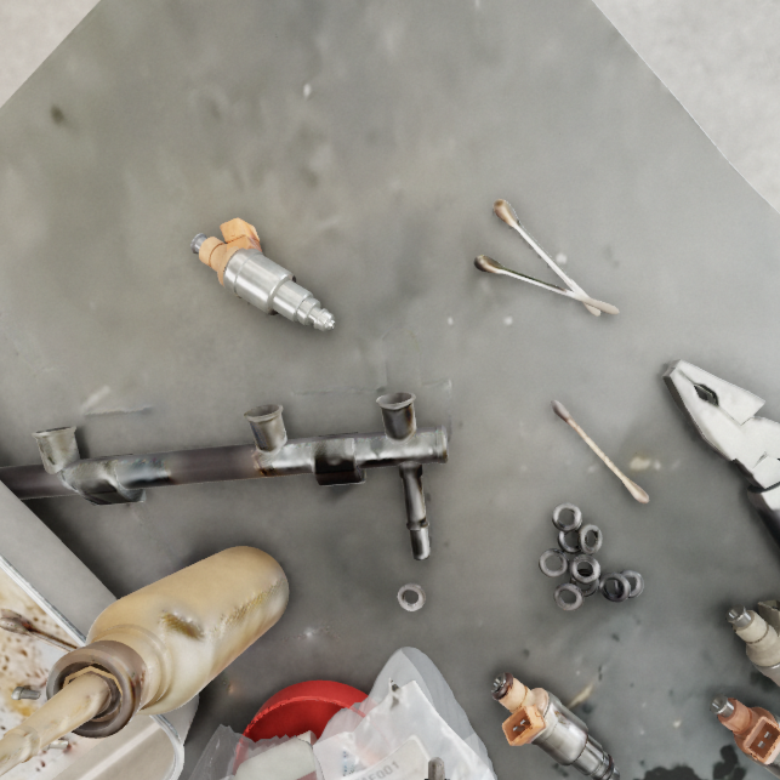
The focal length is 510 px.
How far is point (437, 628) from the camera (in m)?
0.267
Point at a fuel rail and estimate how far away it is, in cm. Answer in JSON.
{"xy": [254, 461], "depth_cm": 24.6}
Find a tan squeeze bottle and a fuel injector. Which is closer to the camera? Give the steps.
Tan squeeze bottle: pixel (231, 604), depth ≈ 21.4 cm
Fuel injector: pixel (761, 729), depth ≈ 23.8 cm
Depths: 21.4 < 23.8
Closer to the camera: tan squeeze bottle
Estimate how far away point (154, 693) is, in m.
0.179
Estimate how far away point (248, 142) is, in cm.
25.6
